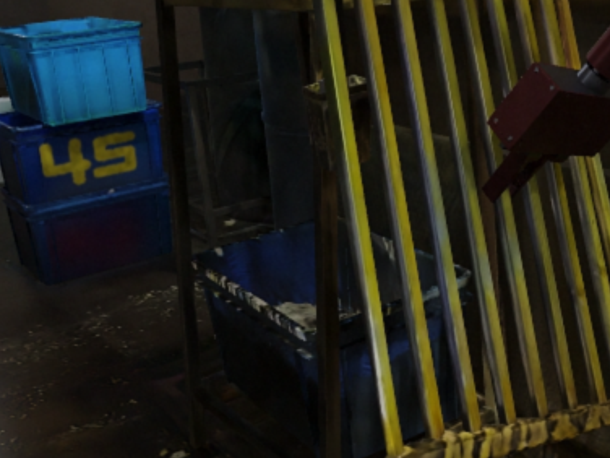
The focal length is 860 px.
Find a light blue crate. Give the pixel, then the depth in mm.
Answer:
(78, 51), 2548 mm

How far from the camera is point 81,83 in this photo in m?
2.584

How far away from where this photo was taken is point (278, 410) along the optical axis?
5.217ft

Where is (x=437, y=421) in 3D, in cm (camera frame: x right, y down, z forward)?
(12.7, 18.5, 83.0)

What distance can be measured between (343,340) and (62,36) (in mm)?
1544

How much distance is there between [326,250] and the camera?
127.7 cm

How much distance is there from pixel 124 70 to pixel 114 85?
0.176ft

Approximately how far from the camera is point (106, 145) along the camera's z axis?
275.9 cm

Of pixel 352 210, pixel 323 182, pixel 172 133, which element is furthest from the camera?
pixel 172 133

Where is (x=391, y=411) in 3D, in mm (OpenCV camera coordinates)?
(80, 168, 797)

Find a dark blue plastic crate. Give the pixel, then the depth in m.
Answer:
[51,221], 2.710 m

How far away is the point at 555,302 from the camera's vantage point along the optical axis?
98.8 cm

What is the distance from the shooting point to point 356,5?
889 mm

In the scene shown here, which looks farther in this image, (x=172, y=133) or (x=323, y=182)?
(x=172, y=133)

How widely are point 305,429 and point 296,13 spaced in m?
0.812

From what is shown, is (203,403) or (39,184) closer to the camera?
(203,403)

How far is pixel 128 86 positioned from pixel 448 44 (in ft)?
6.086

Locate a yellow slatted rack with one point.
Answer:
[472, 445]

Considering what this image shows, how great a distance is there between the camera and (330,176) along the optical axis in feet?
4.099

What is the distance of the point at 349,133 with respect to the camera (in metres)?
0.832
